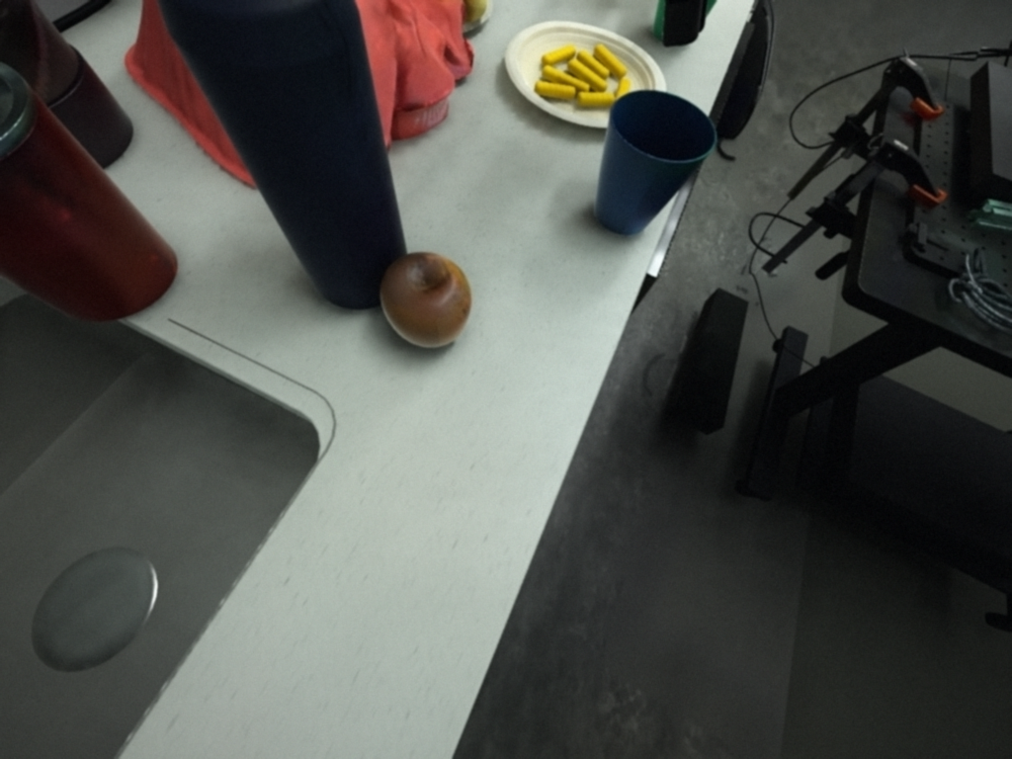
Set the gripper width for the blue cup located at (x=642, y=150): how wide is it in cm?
7.0 cm.
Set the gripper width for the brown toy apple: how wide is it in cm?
5.7 cm.
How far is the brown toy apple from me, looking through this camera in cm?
23.8 cm.
